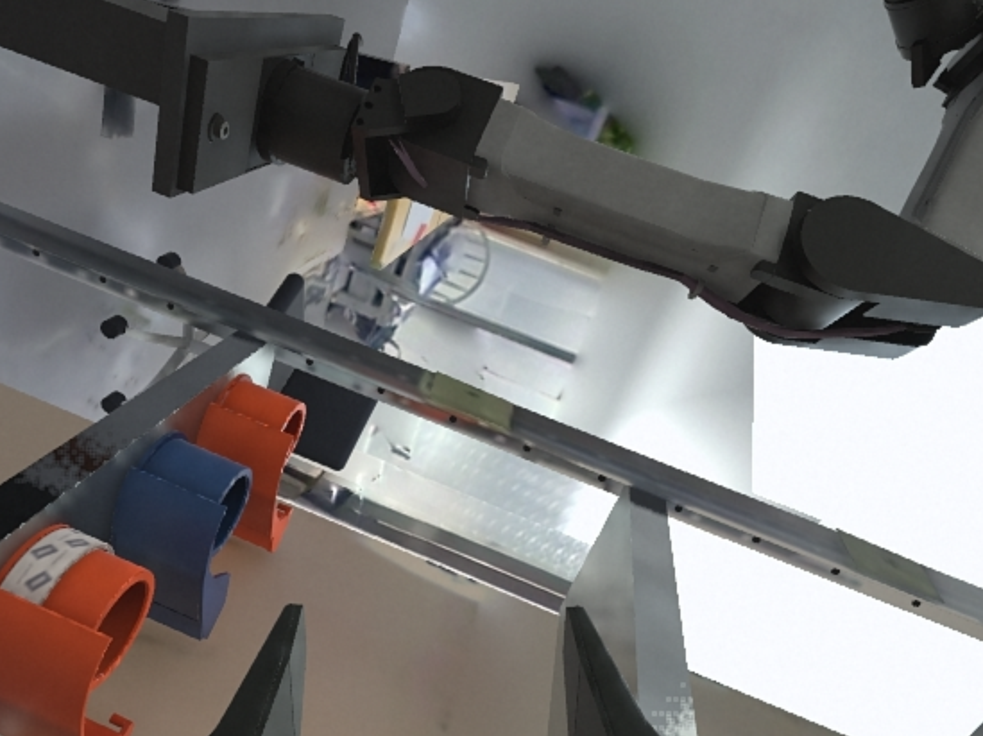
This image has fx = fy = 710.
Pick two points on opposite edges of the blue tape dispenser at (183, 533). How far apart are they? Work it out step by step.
Physical size ≈ 8.7 cm
Edges: (113, 518), (225, 543)
Apparent size = sqrt((225 - 113)^2 + (543 - 518)^2) = 115 px
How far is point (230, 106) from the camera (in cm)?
41.3
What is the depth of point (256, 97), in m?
0.441
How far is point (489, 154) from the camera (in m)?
0.440
